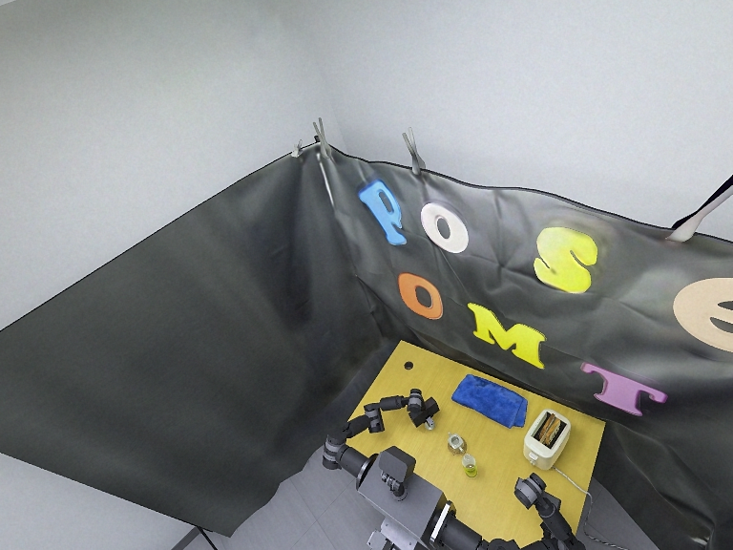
[request] Tell me how far into the scene the white toaster seen at x=534, y=453 sits, measured from the camera. (in metres) Answer in a sentence.
[reply] In this image, the depth of the white toaster seen at x=534, y=453 is roughly 1.63 metres.
[request] Report the depth value at the blue folded towel seen at x=499, y=409. (in metres) Answer in a sentence.
[reply] The photo places the blue folded towel seen at x=499, y=409 at a depth of 1.93 metres.
[request] Find which of the surface at x=296, y=495 and the surface at x=594, y=508 lies farther from the camera. Answer in a sentence.
[reply] Seen from the camera, of the surface at x=296, y=495 and the surface at x=594, y=508 the further one is the surface at x=296, y=495.
[request] I need to know: is the surface at x=488, y=433 over 1.2 metres from the camera?
[reply] Yes
[request] In this image, is the surface at x=513, y=450 over 2.5 metres away from the camera?
[reply] No
[request] How far does the white toaster seen at x=534, y=453 sit from the blue folded towel seen at x=499, y=409? (in metres) Answer in a sentence.
[reply] Taking depth into account, the blue folded towel seen at x=499, y=409 and the white toaster seen at x=534, y=453 are 0.31 metres apart.
[request] What's the distance from my viewpoint to the surface at x=481, y=411? (in metres) Answer in a sentence.
[reply] The photo places the surface at x=481, y=411 at a depth of 1.96 metres.
[request] How much distance lies between the surface at x=582, y=414 and the surface at x=454, y=480, point to point? (in metres) Answer in a sentence.
[reply] As the crow flies, the surface at x=582, y=414 to the surface at x=454, y=480 is 0.73 metres.
